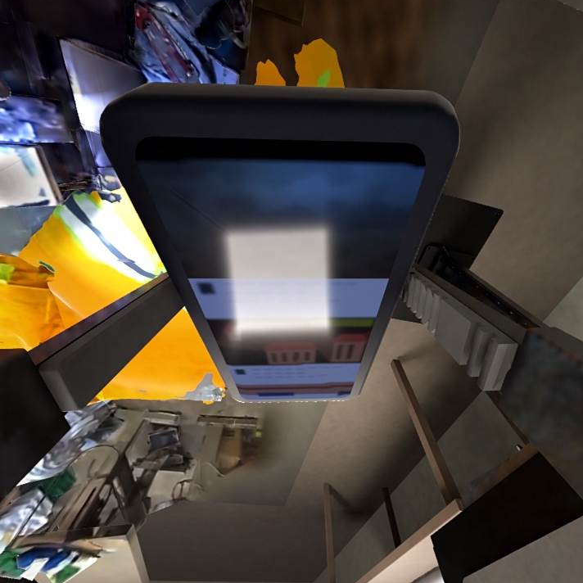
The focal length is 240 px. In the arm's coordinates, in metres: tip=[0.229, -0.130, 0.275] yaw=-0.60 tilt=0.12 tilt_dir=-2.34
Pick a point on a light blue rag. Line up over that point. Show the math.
Light blue rag: pixel (185, 26)
Spot straight below the gripper: (303, 183)
Error right in the picture ≈ -0.128 m
Error up in the picture ≈ 0.171 m
Picture right, in the arm's axes = (cos(yaw), sin(yaw)) = (cos(-0.60), sin(-0.60)) = (0.825, -0.565)
Picture up, in the arm's axes = (-sin(yaw), cos(yaw)) = (0.565, 0.825)
Move = error right × picture right + error up × picture up = -0.128 × (0.825, -0.565) + 0.171 × (0.565, 0.825) = (-0.009, 0.213) m
New position = tip + move = (0.229, -0.130) + (-0.009, 0.213) = (0.220, 0.083) m
Distance to move = √((-0.009)² + 0.213²) = 0.213 m
Lined up to begin with (within 0.02 m)? 0.213 ≥ 0.02, so no
